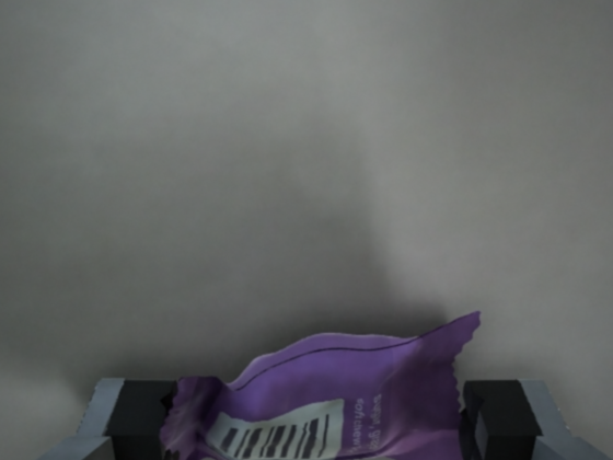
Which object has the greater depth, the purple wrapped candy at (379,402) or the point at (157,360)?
the point at (157,360)
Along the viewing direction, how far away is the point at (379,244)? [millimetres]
approx. 131 millimeters
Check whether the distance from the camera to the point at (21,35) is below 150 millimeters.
yes
